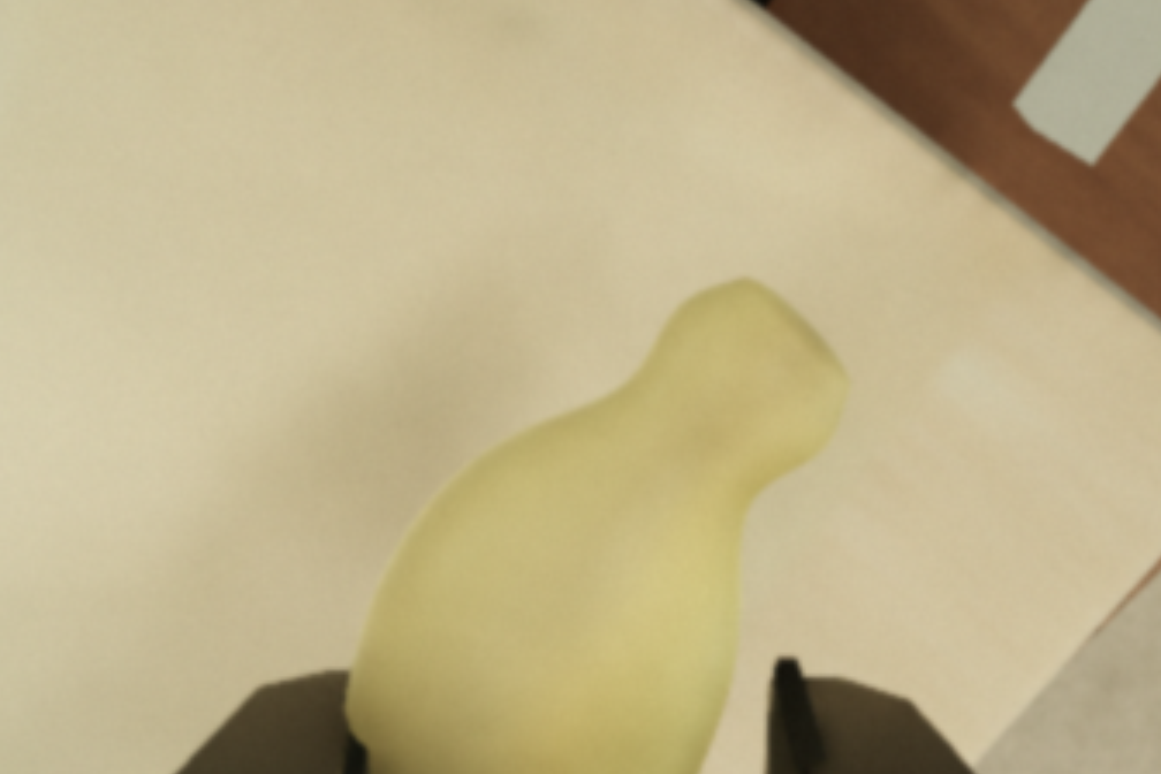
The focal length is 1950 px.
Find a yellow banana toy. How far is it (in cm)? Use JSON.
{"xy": [578, 651], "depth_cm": 15.2}
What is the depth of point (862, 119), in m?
0.207
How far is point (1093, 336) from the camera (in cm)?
21.6
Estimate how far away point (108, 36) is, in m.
0.202
